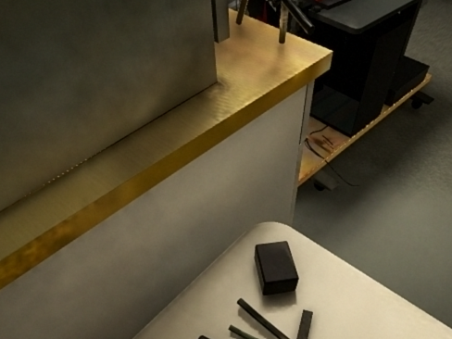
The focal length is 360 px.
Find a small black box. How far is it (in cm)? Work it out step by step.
Pixel: (278, 275)
Opposite edges: (270, 242), (282, 292)
Apparent span = sqrt((282 - 270)**2 + (292 - 242)**2) = 51 px
Real span ~ 6.7 cm
Distance from the camera = focal length * real span / apparent span = 360 * 6.7 / 51 = 47.3 cm
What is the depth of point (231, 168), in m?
0.50
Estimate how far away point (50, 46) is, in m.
0.28
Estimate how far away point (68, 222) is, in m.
0.31
